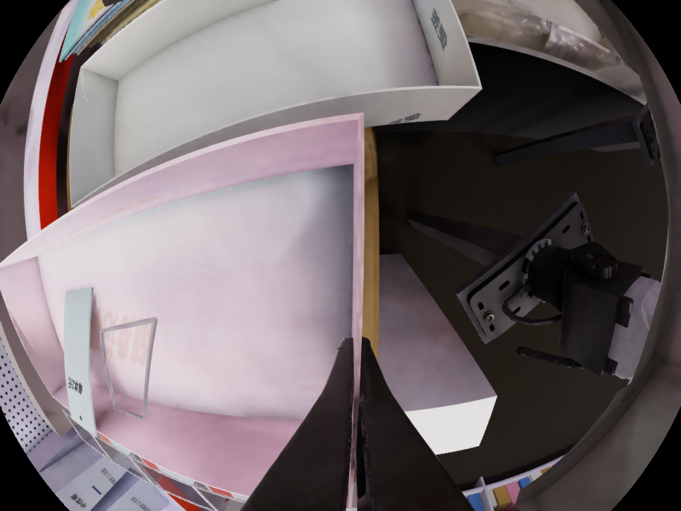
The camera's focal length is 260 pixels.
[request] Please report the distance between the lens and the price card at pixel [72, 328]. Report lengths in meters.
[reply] About 0.133m from the camera.
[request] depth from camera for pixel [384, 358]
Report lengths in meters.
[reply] Depth: 0.334m.
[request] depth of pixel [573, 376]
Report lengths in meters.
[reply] Roughly 1.064m.
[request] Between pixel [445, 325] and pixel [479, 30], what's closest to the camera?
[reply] Pixel [479, 30] is closer to the camera.
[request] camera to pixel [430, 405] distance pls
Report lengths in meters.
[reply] Depth: 0.231m.
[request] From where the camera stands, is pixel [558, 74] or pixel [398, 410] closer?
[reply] Going with pixel [398, 410].
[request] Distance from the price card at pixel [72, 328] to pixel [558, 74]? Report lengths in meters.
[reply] Looks like 0.845m.
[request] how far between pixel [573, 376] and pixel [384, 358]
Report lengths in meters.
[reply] roughly 1.785m
